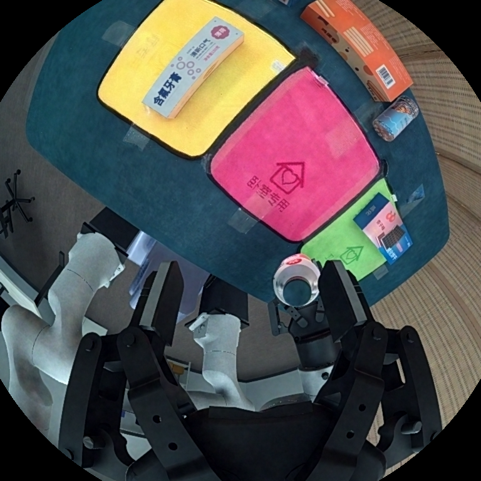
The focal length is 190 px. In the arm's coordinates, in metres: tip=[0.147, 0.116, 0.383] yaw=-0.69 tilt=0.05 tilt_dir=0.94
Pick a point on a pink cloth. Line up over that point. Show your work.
Pink cloth: at (317, 177)
Spot straight below the gripper: (244, 155)
Error right in the picture ≈ 0.148 m
Error up in the picture ≈ -0.037 m
Picture right, in the arm's axes = (cos(yaw), sin(yaw)) = (cos(-0.69), sin(-0.69)) = (0.771, -0.637)
Picture up, in the arm's axes = (-sin(yaw), cos(yaw)) = (0.637, 0.771)
Move = error right * picture right + error up * picture up = 0.148 * (0.771, -0.637) + (-0.037) * (0.637, 0.771) = (0.091, -0.123) m
New position = tip + move = (0.147, 0.116) + (0.091, -0.123) = (0.238, -0.007) m
Length of the move = sqrt(0.091^2 + (-0.123)^2) = 0.153 m
Lined up to begin with (within 0.02 m)? 0.153 >= 0.02, so no
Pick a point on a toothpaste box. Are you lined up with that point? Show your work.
Toothpaste box: at (188, 73)
Spot straight below the gripper: (244, 155)
Error right in the picture ≈ -0.086 m
Error up in the picture ≈ 0.152 m
Picture right, in the arm's axes = (cos(yaw), sin(yaw)) = (cos(-0.69), sin(-0.69)) = (0.771, -0.637)
Picture up, in the arm's axes = (-sin(yaw), cos(yaw)) = (0.637, 0.771)
Move = error right * picture right + error up * picture up = -0.086 * (0.771, -0.637) + 0.152 * (0.637, 0.771) = (0.031, 0.172) m
New position = tip + move = (0.147, 0.116) + (0.031, 0.172) = (0.178, 0.288) m
Length of the move = sqrt(0.031^2 + 0.172^2) = 0.175 m
Lined up (within 0.02 m)? 0.175 >= 0.02, so no
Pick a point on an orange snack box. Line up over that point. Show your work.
Orange snack box: at (381, 80)
Spot straight below the gripper: (244, 155)
Error right in the picture ≈ 0.239 m
Error up in the picture ≈ 0.186 m
Picture right, in the arm's axes = (cos(yaw), sin(yaw)) = (cos(-0.69), sin(-0.69)) = (0.771, -0.637)
Picture up, in the arm's axes = (-sin(yaw), cos(yaw)) = (0.637, 0.771)
Move = error right * picture right + error up * picture up = 0.239 * (0.771, -0.637) + 0.186 * (0.637, 0.771) = (0.303, -0.009) m
New position = tip + move = (0.147, 0.116) + (0.303, -0.009) = (0.450, 0.107) m
Length of the move = sqrt(0.303^2 + (-0.009)^2) = 0.303 m
Lined up to begin with (within 0.02 m)? 0.303 >= 0.02, so no
